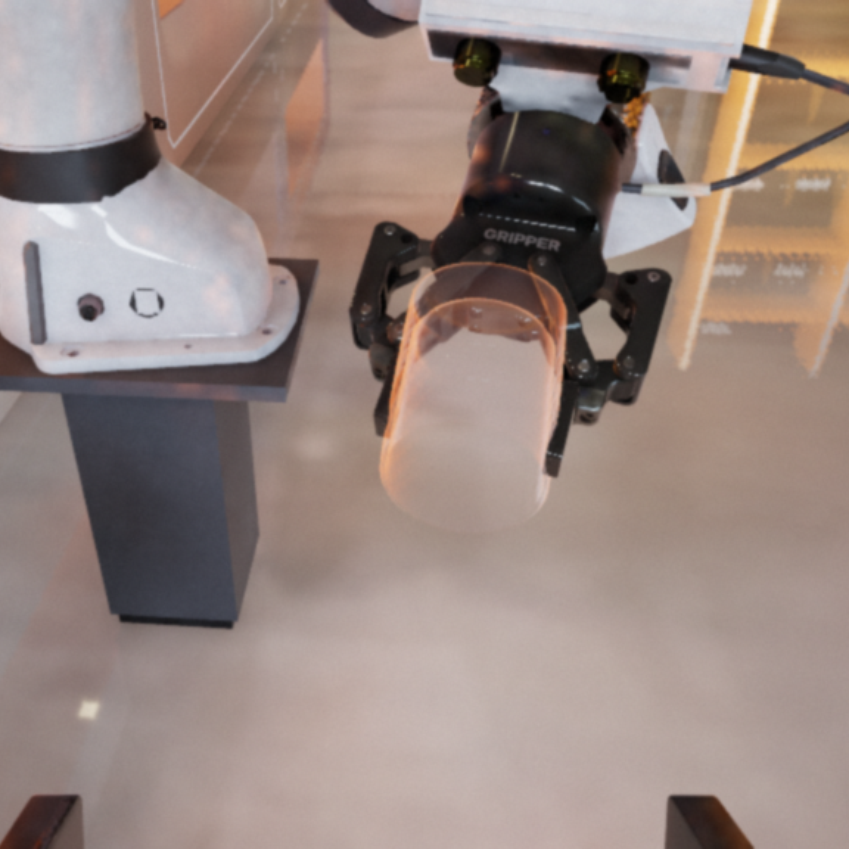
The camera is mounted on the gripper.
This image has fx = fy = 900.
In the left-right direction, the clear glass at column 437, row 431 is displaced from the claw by three centimetres right.
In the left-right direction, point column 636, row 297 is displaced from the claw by twelve centimetres right.
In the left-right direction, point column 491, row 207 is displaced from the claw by six centimetres right.
